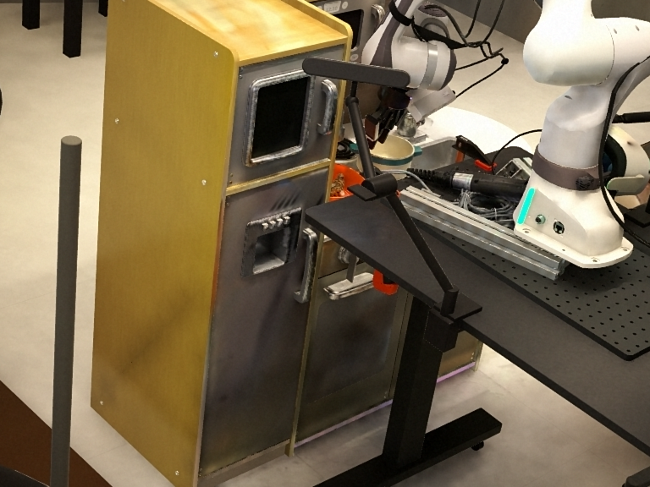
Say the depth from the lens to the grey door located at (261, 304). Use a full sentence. The grey door located at (261, 304) lies at roughly 268 cm from the camera.
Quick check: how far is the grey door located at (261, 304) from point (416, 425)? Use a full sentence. The actual distance between the grey door located at (261, 304) and point (416, 425) is close to 45 cm.
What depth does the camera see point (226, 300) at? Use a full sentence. Along the camera's viewing axis, point (226, 300) is 261 cm out.
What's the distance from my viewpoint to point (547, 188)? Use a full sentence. The camera is separated from point (547, 188) by 232 cm.
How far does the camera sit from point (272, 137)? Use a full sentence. Measured from the camera, point (272, 137) is 248 cm away.
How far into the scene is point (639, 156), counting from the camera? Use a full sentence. The camera is separated from point (639, 156) by 251 cm.
